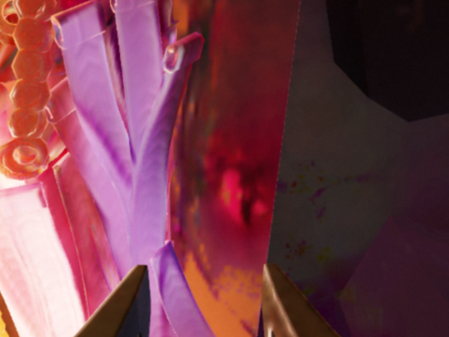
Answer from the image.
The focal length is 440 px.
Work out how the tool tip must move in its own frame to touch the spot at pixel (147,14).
left: 2.5 cm / up: 4.5 cm / forward: 10.9 cm
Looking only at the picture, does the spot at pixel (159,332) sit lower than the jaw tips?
yes
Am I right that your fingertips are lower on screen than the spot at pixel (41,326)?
no
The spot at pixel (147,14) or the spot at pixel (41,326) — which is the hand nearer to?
the spot at pixel (147,14)
